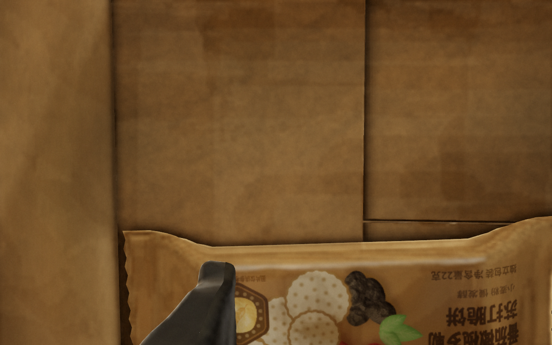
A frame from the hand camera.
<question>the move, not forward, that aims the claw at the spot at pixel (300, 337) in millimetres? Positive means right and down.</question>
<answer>(-35, 48)</answer>
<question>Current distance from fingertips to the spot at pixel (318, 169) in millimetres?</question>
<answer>82</answer>
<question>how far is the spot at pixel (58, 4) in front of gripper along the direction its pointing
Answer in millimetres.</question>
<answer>61</answer>
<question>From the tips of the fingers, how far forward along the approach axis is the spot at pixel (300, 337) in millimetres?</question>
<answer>48</answer>
